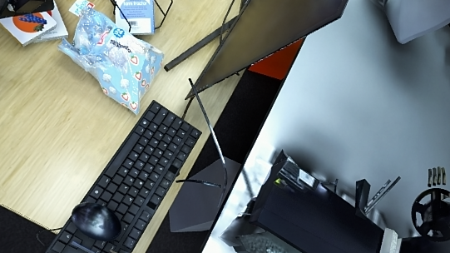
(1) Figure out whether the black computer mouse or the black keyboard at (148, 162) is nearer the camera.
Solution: The black computer mouse.
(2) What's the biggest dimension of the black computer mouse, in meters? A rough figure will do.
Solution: 0.09 m.
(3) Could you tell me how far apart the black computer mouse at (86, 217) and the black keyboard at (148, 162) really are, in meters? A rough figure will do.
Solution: 0.16 m.
